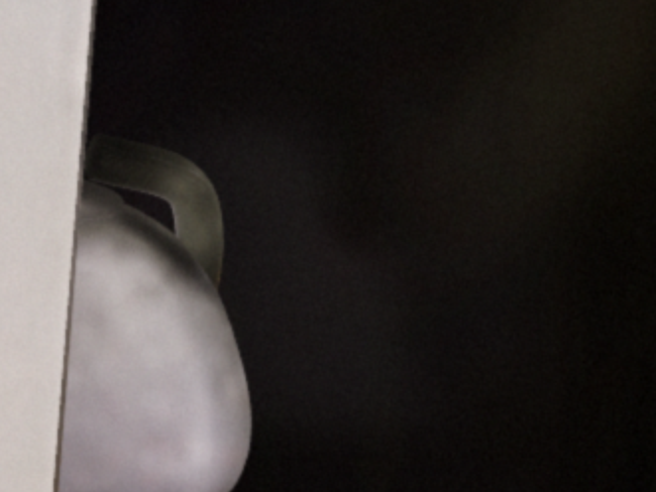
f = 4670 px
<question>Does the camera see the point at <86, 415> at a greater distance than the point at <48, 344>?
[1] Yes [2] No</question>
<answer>1</answer>
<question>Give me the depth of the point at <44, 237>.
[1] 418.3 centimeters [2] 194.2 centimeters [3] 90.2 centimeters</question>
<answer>3</answer>
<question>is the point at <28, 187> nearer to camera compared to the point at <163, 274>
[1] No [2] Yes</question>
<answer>2</answer>
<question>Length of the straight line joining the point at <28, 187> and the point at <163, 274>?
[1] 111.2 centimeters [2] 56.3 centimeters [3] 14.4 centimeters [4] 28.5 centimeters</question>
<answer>4</answer>
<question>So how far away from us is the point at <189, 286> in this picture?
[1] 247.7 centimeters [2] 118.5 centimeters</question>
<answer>2</answer>
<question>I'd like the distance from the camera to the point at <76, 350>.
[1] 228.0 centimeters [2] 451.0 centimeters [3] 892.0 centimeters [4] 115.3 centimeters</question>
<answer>4</answer>
